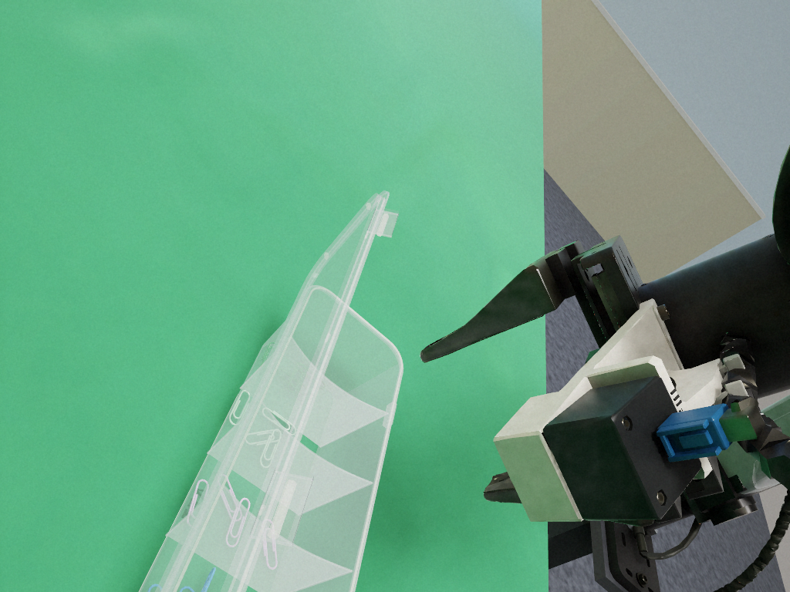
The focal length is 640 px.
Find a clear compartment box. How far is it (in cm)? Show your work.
Location: (323, 425)
Edge pixels: (244, 382), (385, 452)
Span in the image = √((385 − 244)² + (452 − 382)²) = 157 px
Real span ≈ 9.8 cm
Depth = focal length × real span / span in the image = 640 × 9.8 / 157 = 39.9 cm
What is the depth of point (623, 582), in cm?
60.0
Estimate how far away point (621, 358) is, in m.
0.213
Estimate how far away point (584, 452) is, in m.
0.174
